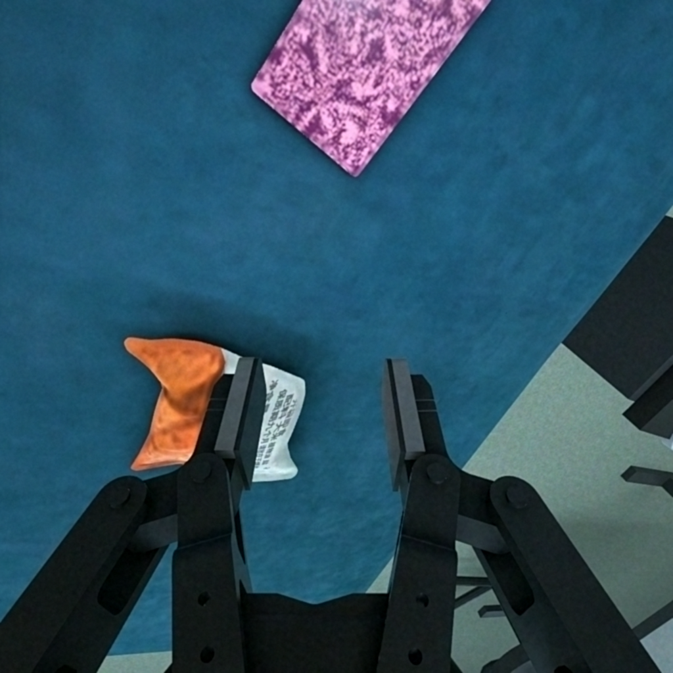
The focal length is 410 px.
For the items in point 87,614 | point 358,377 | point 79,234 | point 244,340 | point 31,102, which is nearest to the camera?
point 87,614

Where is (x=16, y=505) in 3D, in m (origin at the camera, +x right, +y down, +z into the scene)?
(-0.201, 0.106, 0.260)

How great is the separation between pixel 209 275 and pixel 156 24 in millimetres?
100

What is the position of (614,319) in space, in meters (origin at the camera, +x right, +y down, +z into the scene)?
(0.254, -0.016, 0.378)

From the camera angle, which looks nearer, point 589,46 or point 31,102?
point 31,102

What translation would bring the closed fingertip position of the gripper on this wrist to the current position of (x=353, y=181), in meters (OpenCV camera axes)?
(0.013, -0.090, 0.055)

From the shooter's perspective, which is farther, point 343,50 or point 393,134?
point 393,134

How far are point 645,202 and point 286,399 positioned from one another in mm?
237

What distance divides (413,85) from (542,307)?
0.163m

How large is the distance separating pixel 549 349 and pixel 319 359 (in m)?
0.166

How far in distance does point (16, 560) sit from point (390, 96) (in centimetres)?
37.2

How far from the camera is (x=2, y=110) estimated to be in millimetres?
153

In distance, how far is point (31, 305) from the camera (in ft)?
0.638

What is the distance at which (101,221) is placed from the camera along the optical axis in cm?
18.1

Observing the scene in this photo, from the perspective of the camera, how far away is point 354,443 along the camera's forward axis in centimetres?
30.0

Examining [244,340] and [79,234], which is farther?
[244,340]

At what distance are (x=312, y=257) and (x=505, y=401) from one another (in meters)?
0.193

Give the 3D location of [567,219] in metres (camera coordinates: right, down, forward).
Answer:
(0.131, -0.066, 0.235)

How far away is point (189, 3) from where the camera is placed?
14.9cm

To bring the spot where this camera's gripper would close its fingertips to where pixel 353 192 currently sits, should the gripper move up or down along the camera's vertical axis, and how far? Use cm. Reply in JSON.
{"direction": "up", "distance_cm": 8.6}

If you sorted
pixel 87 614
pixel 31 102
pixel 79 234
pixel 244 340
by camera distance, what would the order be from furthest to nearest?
pixel 244 340 → pixel 79 234 → pixel 31 102 → pixel 87 614

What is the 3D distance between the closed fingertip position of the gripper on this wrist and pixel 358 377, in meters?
0.126

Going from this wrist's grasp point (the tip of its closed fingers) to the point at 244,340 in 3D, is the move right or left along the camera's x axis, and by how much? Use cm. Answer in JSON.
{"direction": "left", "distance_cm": 4.7}

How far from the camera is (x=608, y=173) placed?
22.5cm

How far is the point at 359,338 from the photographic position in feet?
0.815

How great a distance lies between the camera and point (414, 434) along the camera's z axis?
114 millimetres

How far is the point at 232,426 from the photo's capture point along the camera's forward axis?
116mm
